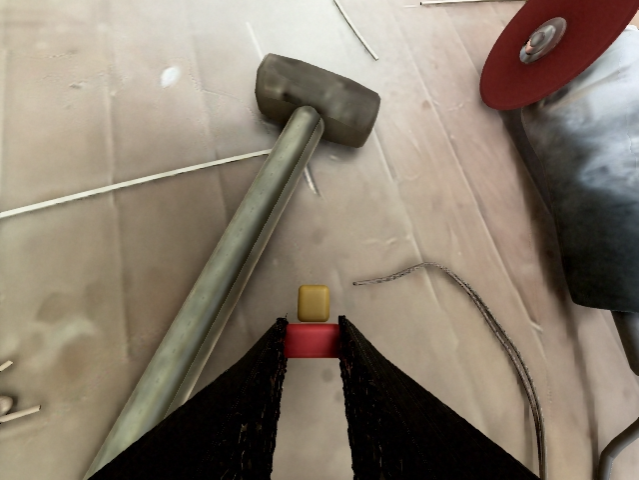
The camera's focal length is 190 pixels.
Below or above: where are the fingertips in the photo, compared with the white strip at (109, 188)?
below
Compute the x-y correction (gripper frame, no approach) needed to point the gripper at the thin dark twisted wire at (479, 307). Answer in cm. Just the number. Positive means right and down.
13.9, 3.4
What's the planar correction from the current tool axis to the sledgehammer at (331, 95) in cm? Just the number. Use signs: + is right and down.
1.5, -12.7
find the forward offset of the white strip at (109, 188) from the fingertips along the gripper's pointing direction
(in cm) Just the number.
8.1
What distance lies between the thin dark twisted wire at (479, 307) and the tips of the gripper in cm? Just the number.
15.3
